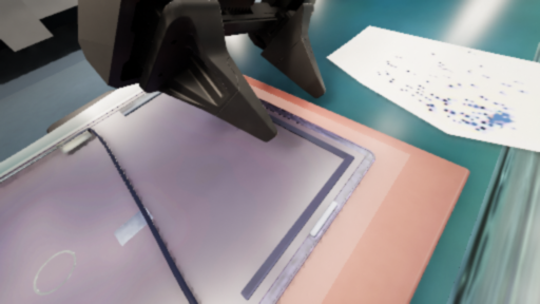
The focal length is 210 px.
I'd like to know how much farther the spot at pixel (112, 150) is than the orange tray @ (415, 202) from where the camera is. (Unit: mm) Answer in JSON.
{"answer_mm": 58}
The spot at pixel (341, 75) or the spot at pixel (130, 22), farther from camera? Answer in JSON.
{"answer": "spot at pixel (341, 75)"}
Of the spot at pixel (464, 51) and the spot at pixel (434, 118), which lies nearer to the camera? Answer in JSON.
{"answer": "spot at pixel (434, 118)"}
Estimate depth: the white paper sheet @ (467, 89). (Unit: mm) Answer in JSON.
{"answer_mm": 199}
How far does the camera sit from the spot at pixel (230, 99) in mm? Answer in JSON.
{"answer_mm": 121}
How long would a straight line from the white paper sheet @ (467, 89) to the orange tray @ (415, 202) be in mm? Answer in JSON.
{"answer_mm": 151}
